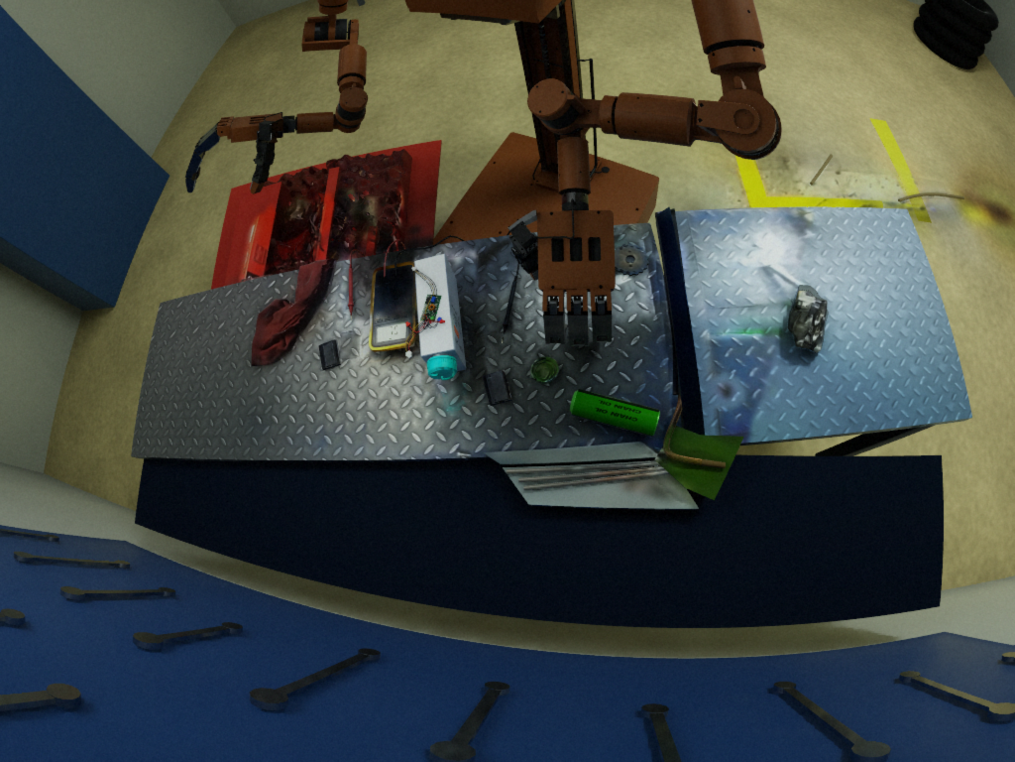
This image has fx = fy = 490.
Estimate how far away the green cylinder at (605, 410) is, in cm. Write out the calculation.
Physical size ≈ 15.2 cm
Endpoints: (570, 401), (657, 423)
Apparent size = sqrt((657 - 570)^2 + (423 - 401)^2) = 90 px
Distance = focal length * physical size / apparent size = 490 * 15.2 / 90 = 82.8 cm
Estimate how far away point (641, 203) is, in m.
1.451
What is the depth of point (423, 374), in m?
0.933
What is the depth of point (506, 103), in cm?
212.1
